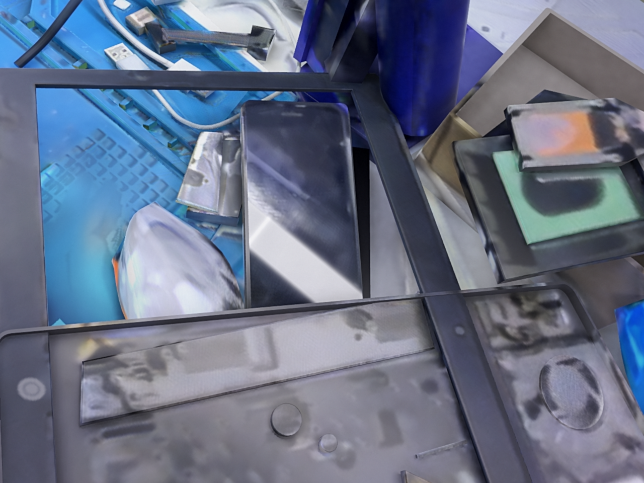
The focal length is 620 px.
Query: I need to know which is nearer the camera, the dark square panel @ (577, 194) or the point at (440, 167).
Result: The dark square panel @ (577, 194)
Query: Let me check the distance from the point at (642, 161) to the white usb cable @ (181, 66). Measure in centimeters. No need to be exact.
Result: 28cm
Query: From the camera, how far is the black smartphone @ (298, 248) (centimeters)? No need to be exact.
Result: 34cm
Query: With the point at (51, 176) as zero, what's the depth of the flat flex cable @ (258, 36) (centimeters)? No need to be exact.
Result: 6cm
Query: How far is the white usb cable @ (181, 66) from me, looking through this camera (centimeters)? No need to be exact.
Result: 39cm
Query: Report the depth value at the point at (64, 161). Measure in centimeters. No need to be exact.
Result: 36cm
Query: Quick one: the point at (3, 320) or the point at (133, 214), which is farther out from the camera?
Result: The point at (133, 214)
